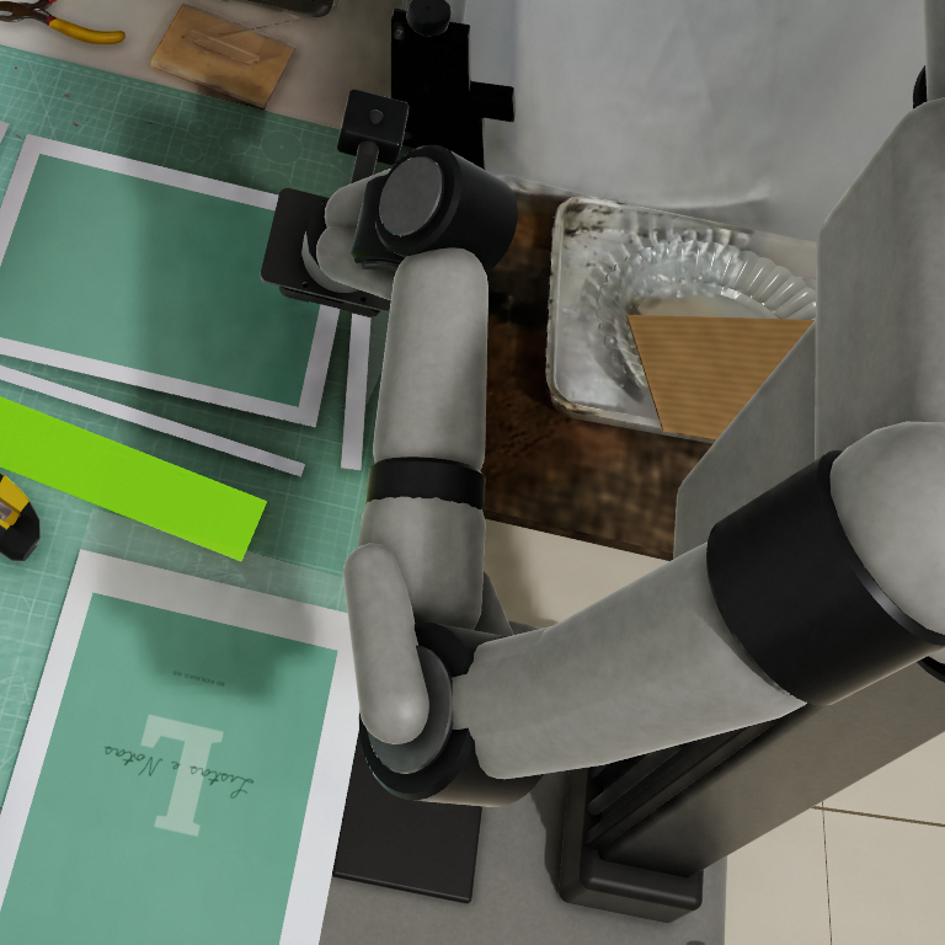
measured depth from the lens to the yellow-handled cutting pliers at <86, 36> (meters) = 1.204
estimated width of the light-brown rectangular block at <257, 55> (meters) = 0.103
